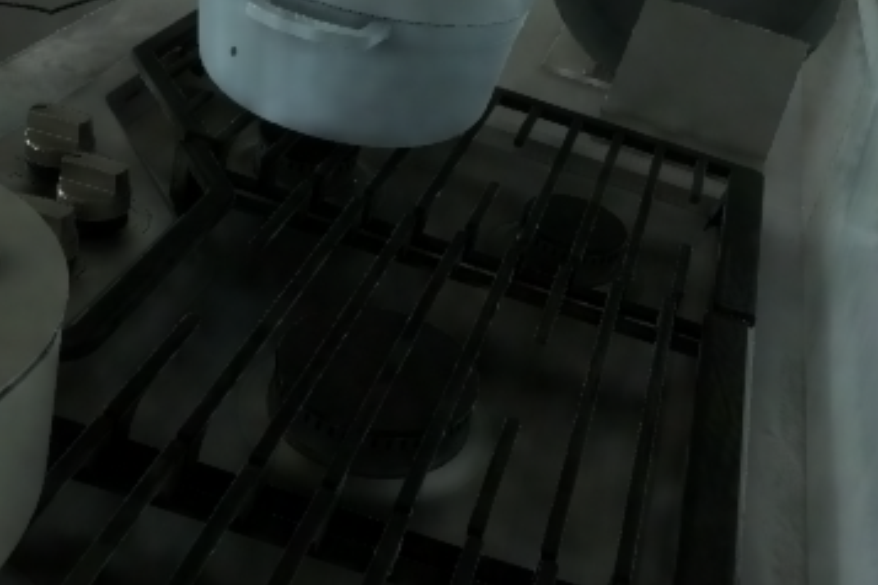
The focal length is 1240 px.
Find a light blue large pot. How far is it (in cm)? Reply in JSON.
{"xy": [306, 74], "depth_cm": 81.4}
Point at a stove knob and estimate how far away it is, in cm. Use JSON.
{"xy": [43, 148], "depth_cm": 77.7}
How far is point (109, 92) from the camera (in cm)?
91.7
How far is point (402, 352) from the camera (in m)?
0.668
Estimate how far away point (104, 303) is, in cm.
63.6
